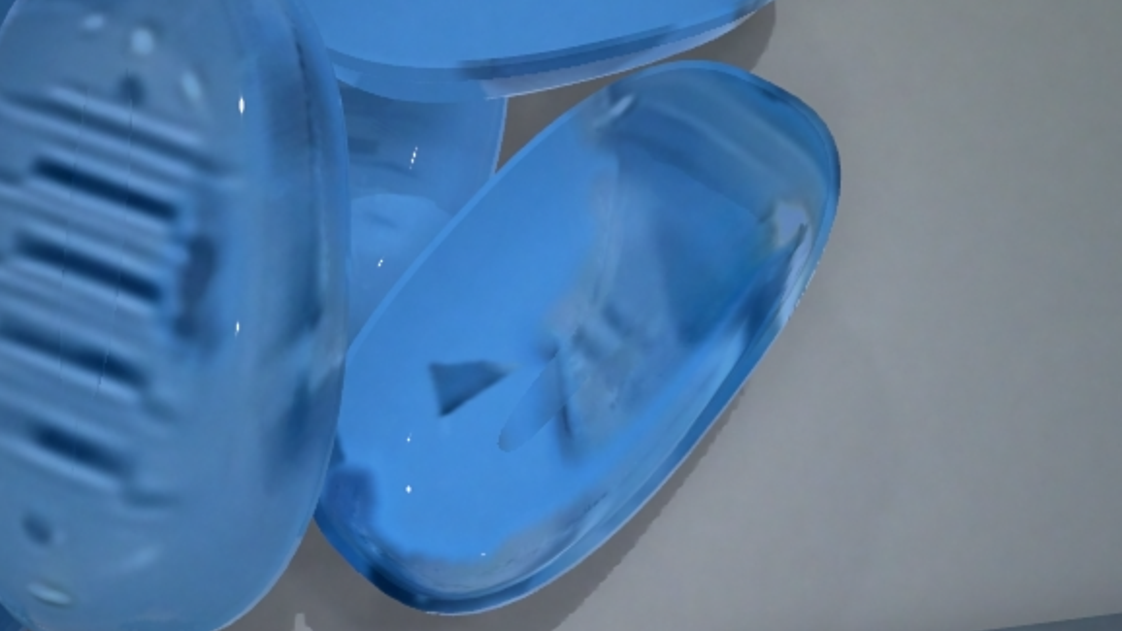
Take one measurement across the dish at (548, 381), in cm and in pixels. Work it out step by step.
True span ≈ 11.5 cm
Opposite edges: (366, 579), (778, 86)
Span in the image = √((778 − 366)² + (579 − 86)²) = 642 px
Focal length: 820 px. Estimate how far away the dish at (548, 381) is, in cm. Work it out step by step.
Depth = focal length × true span ÷ span in the image = 820 × 11.5 ÷ 642 = 14.7 cm
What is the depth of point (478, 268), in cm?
16.0
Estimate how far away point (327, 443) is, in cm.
12.1
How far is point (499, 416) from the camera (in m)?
0.156
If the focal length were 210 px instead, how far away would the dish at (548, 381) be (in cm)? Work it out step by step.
Depth = focal length × true span ÷ span in the image = 210 × 11.5 ÷ 642 = 3.8 cm
